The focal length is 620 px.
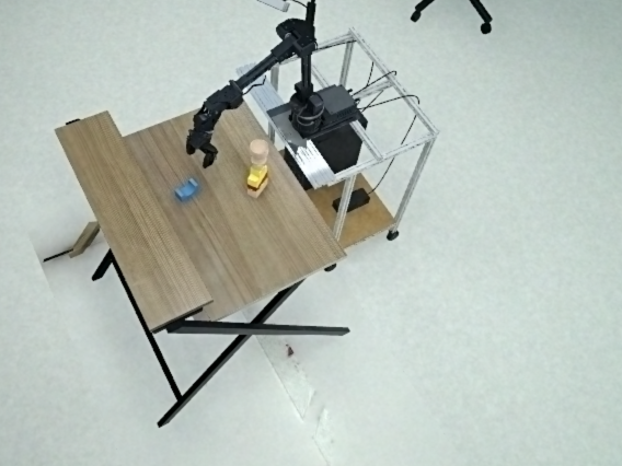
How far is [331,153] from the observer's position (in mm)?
2262

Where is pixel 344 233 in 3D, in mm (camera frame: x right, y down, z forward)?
(126, 2, 2329)

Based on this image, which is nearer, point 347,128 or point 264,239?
point 264,239

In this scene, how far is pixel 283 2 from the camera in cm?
160.6

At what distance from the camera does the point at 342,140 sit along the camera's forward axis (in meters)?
2.23

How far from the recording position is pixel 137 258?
4.802ft

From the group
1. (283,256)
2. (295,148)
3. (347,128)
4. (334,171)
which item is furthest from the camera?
(334,171)

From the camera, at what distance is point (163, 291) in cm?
143.0

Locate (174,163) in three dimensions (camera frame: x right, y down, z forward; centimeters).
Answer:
(-39.1, -19.9, 175.9)

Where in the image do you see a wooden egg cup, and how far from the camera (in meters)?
[260,153], 1.551 meters

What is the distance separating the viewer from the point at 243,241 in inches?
65.30

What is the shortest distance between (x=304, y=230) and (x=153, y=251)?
42.3cm

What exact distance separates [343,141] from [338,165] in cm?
15.6

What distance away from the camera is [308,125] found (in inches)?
67.97

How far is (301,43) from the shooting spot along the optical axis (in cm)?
147.1

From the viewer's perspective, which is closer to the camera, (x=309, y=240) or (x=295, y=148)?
(x=309, y=240)

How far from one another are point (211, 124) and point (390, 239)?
1.18 m

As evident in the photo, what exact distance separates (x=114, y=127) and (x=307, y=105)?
0.54 meters
